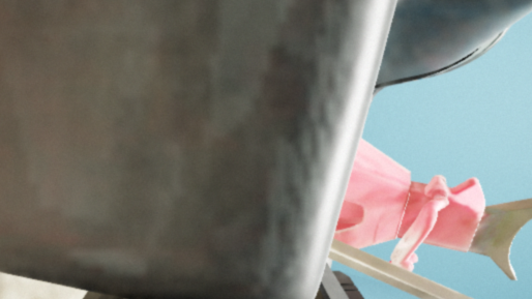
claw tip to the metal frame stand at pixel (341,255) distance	24 centimetres
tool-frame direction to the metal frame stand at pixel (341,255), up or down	down
